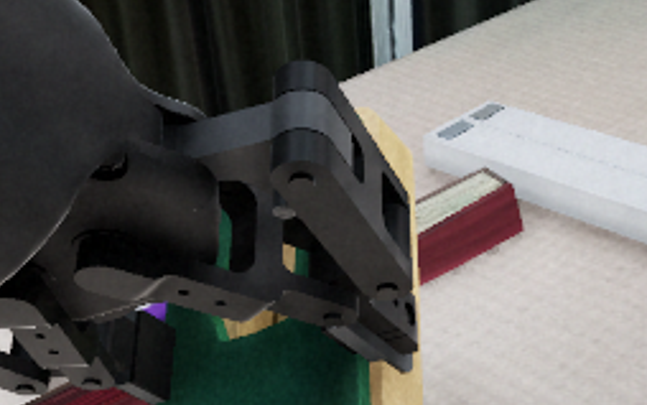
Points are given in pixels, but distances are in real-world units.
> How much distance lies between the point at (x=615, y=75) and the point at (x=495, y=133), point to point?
15.8 cm.
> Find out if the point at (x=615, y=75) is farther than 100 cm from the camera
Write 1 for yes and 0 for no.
0
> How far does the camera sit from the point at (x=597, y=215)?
52.5 cm.
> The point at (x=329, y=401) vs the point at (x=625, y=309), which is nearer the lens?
The point at (x=329, y=401).
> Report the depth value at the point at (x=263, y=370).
27.9 cm.
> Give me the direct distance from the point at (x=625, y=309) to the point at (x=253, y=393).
25.0 cm.
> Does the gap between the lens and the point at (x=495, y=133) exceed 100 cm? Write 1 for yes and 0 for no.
0
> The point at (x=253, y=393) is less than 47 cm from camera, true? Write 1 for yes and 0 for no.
1
